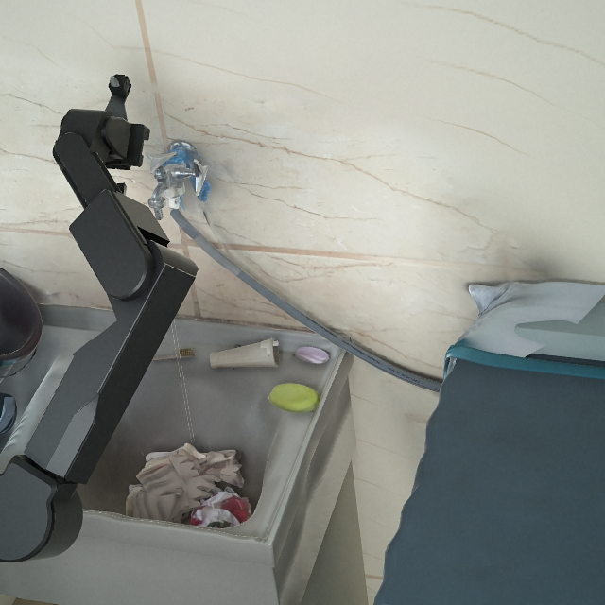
**Question:** Estimate depth: the small lilac soap bar at x=303, y=352.
**Answer:** The photo places the small lilac soap bar at x=303, y=352 at a depth of 8.9 feet.

**Question:** Compute the depth of the green soap bar at x=310, y=397 in camera coordinates.
**Answer:** In camera coordinates, the green soap bar at x=310, y=397 has a depth of 8.5 feet.

**Question:** How much distance separates the camera from the light grey cloth at x=490, y=293?
**Answer:** The range from the camera to the light grey cloth at x=490, y=293 is 8.2 feet.

**Question:** What's the depth of the hose at x=330, y=337 in this frame?
**Answer:** The camera is separated from the hose at x=330, y=337 by 8.8 feet.

**Question:** which of the off-white tapered tube at x=266, y=354 and pixel x=67, y=398 does the camera see from farther away
**Answer:** Of the two, the off-white tapered tube at x=266, y=354 and pixel x=67, y=398, the farther is the off-white tapered tube at x=266, y=354.

**Question:** Tell me: pixel x=29, y=601 or pixel x=202, y=493, which is nearer the camera?
**Answer:** In the depth comparison of pixel x=29, y=601 and pixel x=202, y=493, the closer one is pixel x=202, y=493.

**Question:** camera to the beige cloth at x=177, y=494 distance pls
**Answer:** The scene depth at the beige cloth at x=177, y=494 is 8.7 feet.

**Question:** For my depth test, please say which of pixel x=64, y=118 and pixel x=171, y=509 is the farther object.
**Answer:** Of the pair pixel x=64, y=118 and pixel x=171, y=509, the one farther out is pixel x=171, y=509.

